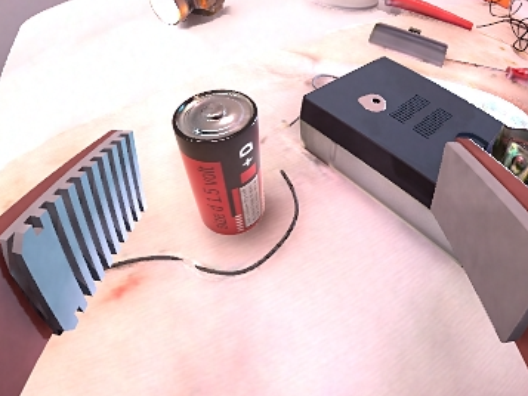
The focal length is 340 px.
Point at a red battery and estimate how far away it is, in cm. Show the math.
Location: (235, 173)
Edges: (186, 171), (260, 153)
Size in pixels = √((260 − 186)² + (171 − 153)²) = 76 px
True size ≈ 2.9 cm
Distance = focal length × true size / size in pixels = 340 × 2.9 / 76 = 13.0 cm
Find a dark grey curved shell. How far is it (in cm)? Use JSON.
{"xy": [426, 50], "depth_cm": 26.6}
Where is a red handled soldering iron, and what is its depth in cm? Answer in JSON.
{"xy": [419, 8], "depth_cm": 33.4}
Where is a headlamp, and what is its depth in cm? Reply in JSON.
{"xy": [170, 0], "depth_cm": 29.0}
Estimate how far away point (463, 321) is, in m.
0.122
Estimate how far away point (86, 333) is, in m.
0.112
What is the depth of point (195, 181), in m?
0.125
